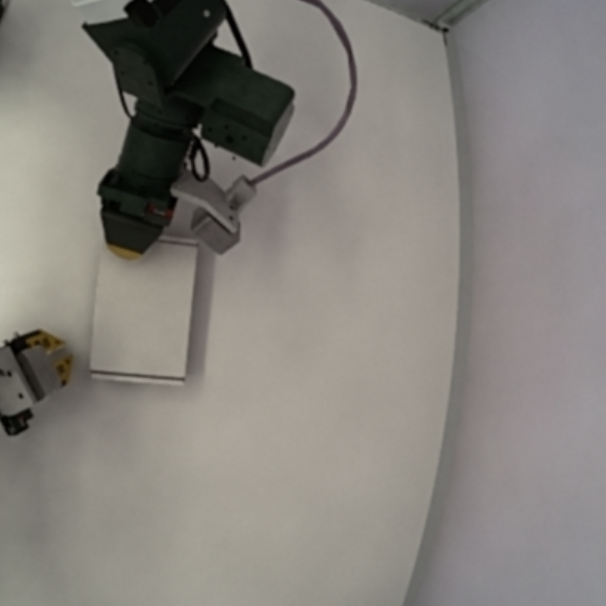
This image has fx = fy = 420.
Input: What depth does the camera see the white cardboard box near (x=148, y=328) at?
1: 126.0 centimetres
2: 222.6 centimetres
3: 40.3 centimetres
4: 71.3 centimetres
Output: 3
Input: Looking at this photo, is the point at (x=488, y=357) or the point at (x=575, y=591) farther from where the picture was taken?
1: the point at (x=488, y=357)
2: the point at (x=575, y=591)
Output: 1
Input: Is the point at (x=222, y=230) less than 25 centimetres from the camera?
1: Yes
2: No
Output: 2
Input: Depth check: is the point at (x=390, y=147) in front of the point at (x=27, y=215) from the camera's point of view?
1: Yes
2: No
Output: 2
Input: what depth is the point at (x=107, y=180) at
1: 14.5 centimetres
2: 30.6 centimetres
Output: 2
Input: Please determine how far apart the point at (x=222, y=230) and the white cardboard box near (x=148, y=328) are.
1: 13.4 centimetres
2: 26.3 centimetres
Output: 1
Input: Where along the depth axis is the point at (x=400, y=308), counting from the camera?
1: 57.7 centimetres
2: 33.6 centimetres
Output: 1
